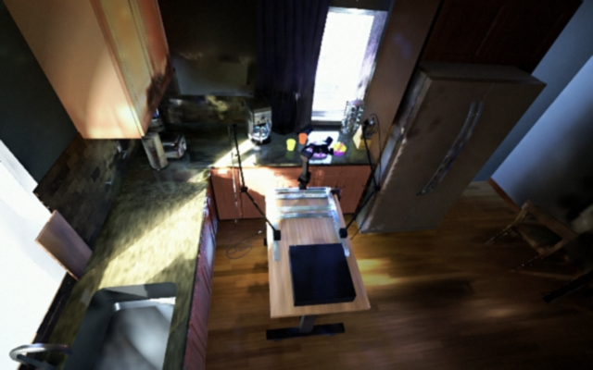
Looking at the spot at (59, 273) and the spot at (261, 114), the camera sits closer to the spot at (59, 273).
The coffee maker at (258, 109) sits 2.21 m from the camera.
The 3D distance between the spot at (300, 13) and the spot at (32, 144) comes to 1.83 m.
